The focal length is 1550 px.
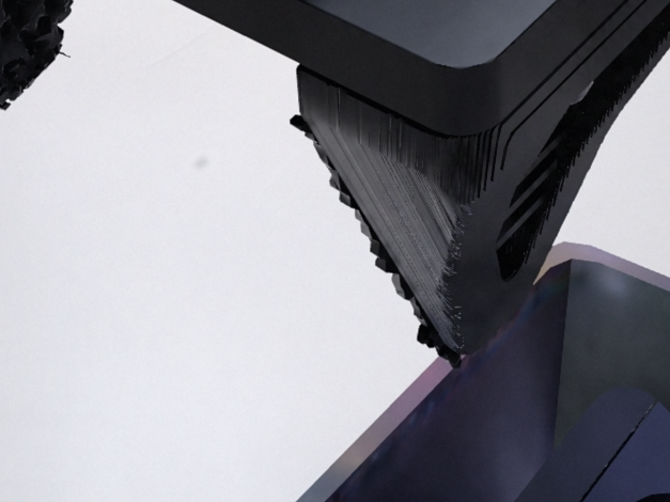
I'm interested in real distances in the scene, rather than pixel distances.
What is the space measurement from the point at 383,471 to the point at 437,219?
0.163 metres

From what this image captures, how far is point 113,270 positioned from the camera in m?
0.490

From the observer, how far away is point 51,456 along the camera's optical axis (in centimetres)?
42.7

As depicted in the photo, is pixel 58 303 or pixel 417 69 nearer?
pixel 417 69

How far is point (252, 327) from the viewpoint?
0.470 m

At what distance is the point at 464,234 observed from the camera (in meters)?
0.156

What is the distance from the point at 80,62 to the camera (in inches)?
23.12

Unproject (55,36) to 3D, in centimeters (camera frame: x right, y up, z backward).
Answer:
(-4.7, 3.6, -26.1)

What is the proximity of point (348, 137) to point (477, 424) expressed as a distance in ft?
0.668

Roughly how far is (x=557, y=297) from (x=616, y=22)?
20.9 centimetres

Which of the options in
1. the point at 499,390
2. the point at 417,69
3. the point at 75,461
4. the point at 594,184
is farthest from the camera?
the point at 594,184

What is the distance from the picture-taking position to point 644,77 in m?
0.193

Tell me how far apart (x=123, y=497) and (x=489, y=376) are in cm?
12.4

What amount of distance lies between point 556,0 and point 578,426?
19.3cm

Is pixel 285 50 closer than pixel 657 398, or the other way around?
pixel 285 50

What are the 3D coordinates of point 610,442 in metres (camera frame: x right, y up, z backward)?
(0.057, -0.040, -0.320)

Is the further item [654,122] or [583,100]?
[654,122]

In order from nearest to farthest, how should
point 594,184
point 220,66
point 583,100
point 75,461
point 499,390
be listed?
point 583,100
point 499,390
point 75,461
point 594,184
point 220,66

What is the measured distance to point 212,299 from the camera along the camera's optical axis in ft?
1.574

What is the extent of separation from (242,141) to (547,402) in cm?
20.7

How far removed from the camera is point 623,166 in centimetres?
53.6

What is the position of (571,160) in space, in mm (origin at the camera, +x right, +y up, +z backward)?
(30, 11, -197)

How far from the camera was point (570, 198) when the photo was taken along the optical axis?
20.6 cm
